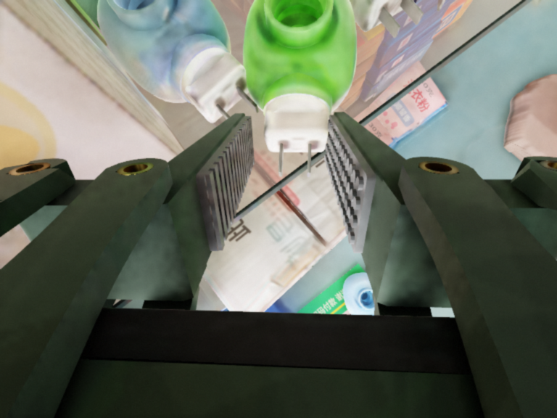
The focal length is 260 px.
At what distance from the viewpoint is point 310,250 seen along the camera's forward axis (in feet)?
0.726

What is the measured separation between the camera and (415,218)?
37 millimetres

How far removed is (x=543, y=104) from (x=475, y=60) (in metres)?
0.123

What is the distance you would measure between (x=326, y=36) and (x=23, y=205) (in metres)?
0.111

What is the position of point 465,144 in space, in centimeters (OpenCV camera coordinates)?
(29.7, -10.2, 41.1)

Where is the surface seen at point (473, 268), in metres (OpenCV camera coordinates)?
(0.017, 0.005, 0.023)

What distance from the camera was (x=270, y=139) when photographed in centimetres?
11.1

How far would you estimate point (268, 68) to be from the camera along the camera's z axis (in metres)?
0.106

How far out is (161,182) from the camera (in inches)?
1.71

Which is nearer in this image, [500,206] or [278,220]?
[500,206]

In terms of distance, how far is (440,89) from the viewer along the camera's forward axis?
1.407 ft

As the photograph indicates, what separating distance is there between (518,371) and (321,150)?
111mm

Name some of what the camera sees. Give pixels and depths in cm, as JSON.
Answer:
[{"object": "blue plug", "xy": [150, 51], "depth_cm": 11.0}, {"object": "green plug", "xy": [294, 67], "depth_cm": 10.4}]

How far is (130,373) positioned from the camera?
0.020 m

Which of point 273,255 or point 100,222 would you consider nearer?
point 100,222

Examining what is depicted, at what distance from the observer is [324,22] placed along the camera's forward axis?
0.099 m

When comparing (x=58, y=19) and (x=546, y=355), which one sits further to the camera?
(x=58, y=19)

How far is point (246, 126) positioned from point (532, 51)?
0.594 meters
